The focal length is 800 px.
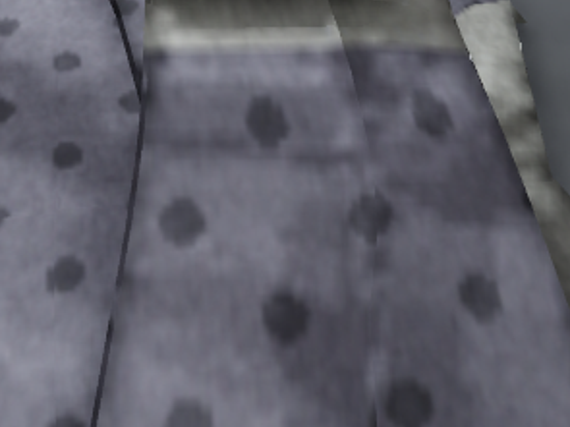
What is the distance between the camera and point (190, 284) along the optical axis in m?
0.147

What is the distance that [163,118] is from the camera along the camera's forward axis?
156 millimetres

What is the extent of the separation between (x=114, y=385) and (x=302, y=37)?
8.2 cm

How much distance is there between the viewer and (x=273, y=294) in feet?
0.488

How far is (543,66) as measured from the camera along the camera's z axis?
0.791ft

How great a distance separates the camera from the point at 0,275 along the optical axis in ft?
0.546

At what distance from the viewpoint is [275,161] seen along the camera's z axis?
0.512ft

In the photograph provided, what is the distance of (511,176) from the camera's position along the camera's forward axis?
0.167m

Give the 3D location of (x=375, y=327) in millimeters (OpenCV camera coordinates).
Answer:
(16, 20, 151)

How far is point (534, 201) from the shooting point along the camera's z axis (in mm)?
198

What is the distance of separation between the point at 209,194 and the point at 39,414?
52 mm

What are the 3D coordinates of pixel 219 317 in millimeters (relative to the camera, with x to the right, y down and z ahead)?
(-12, 19, 146)

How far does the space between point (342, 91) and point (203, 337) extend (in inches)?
2.28

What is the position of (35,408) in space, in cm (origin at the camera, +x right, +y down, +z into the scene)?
(-4.7, 3.6, 14.9)

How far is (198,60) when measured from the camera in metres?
0.164
